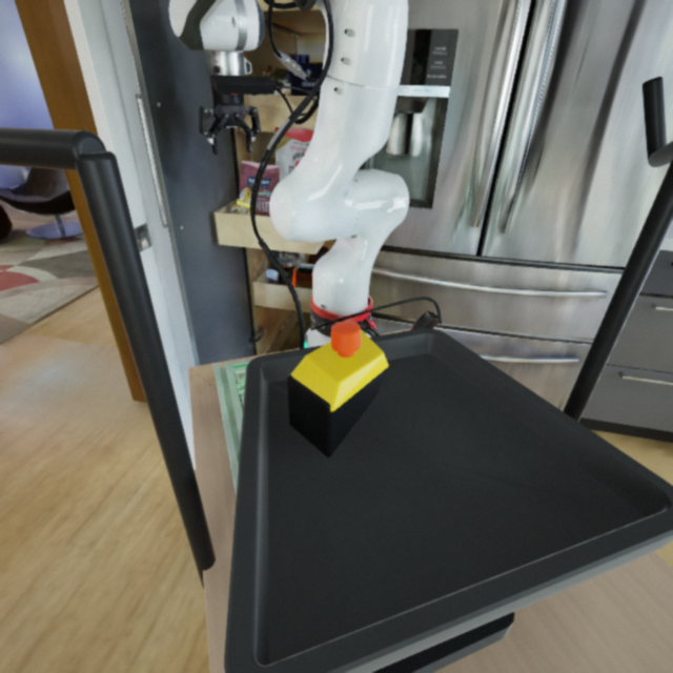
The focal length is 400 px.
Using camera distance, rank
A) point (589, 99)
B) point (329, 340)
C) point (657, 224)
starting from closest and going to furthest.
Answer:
point (657, 224) → point (329, 340) → point (589, 99)

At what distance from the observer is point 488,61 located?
964 mm

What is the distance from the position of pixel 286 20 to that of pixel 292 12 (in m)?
0.20

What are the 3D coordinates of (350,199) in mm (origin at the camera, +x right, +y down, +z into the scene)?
(23, -219, 639)

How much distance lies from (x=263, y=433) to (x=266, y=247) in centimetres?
33.9

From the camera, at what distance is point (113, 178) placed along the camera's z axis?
0.28 meters

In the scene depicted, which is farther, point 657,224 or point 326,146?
point 326,146

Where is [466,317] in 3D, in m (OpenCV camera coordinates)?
(0.425, -0.064, 1.311)

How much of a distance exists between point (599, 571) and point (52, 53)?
1.71 m

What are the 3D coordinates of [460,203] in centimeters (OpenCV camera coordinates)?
(35.2, -37.9, 114.1)

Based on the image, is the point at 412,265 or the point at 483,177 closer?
the point at 483,177

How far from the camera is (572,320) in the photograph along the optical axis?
1253 mm

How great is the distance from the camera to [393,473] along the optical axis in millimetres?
475

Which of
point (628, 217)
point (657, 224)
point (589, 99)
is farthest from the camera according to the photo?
point (628, 217)

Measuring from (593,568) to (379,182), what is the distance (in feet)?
1.90

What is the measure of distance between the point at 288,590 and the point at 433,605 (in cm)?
12.8

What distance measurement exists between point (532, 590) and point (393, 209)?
1.833 feet

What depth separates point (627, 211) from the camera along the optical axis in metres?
1.07

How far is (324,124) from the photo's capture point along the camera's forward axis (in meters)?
0.57

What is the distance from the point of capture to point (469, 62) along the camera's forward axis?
974mm

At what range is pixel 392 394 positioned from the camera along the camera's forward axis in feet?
1.96

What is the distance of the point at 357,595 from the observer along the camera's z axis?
1.179ft

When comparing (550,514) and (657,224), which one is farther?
(657,224)
